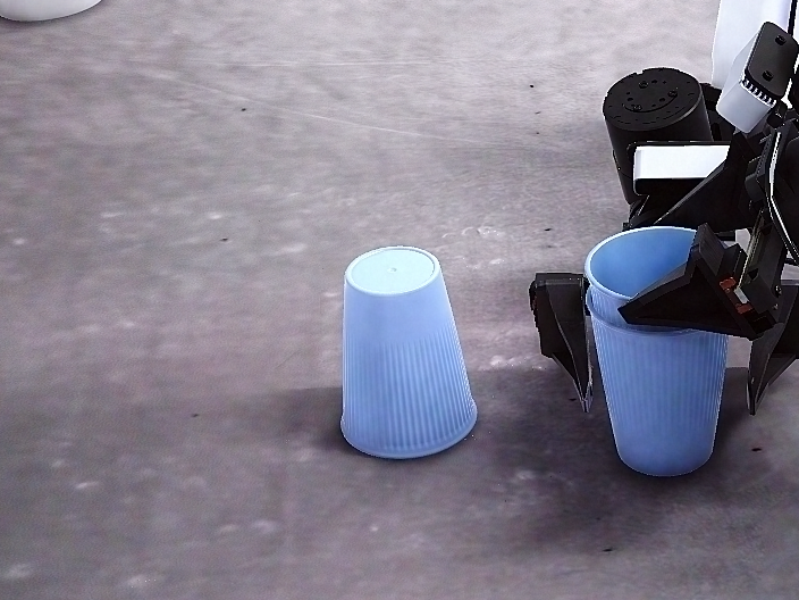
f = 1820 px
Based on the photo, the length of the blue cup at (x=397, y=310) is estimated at 12 cm.
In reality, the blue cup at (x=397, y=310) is 7 cm wide.
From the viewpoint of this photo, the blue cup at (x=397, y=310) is 104 cm away.
